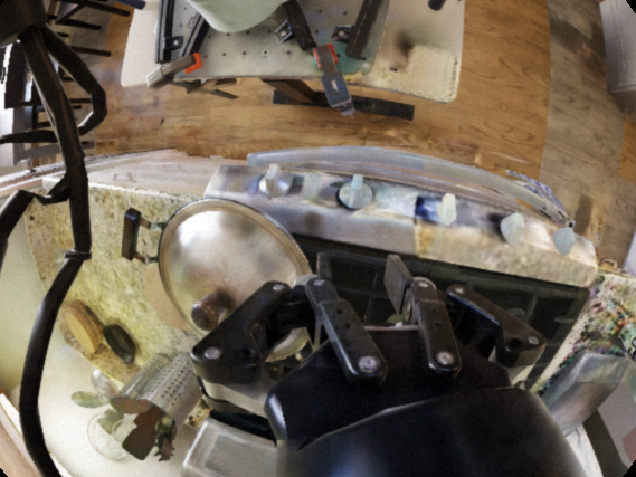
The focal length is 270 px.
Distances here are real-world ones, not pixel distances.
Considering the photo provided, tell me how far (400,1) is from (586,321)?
2.392ft

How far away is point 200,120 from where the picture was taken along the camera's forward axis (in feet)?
4.352

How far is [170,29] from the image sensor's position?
1.183 feet

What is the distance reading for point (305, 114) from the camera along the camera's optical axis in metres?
1.218

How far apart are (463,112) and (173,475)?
1743 millimetres

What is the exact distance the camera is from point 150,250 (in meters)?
0.515

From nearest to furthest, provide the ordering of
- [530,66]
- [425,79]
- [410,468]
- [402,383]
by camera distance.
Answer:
1. [410,468]
2. [402,383]
3. [425,79]
4. [530,66]

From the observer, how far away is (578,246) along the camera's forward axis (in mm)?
338

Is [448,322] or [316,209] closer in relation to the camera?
[448,322]

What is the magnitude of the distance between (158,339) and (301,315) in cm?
71.3

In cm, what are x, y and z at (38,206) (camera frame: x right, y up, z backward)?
(-93.5, 10.7, -54.6)

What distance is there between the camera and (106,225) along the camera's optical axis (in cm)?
52.7

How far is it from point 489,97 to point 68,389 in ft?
7.003

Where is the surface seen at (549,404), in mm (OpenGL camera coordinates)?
(570, -410, -394)

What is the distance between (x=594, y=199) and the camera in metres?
0.984

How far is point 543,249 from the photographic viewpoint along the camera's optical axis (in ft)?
1.108

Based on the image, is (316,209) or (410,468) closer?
(410,468)

